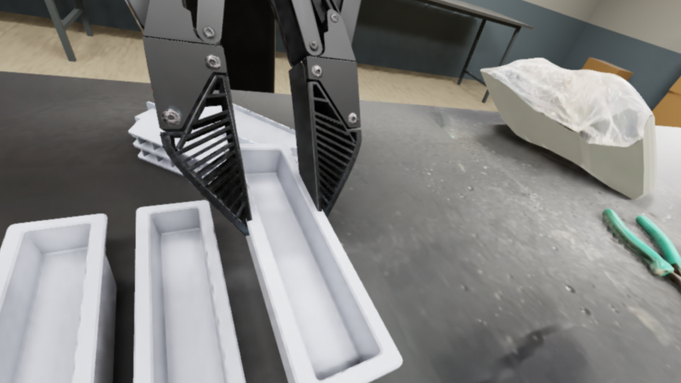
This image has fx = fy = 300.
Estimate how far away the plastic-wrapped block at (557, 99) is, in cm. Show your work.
Physical span ≈ 23.7 cm
Edges: (498, 67), (657, 155)
Span in the image = sqrt((657 - 498)^2 + (155 - 67)^2) = 182 px
Distance = focal length * physical span / span in the image = 300 * 23.7 / 182 = 39.1 cm
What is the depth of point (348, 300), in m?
0.116
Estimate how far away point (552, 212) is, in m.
0.351
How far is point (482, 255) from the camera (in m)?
0.263
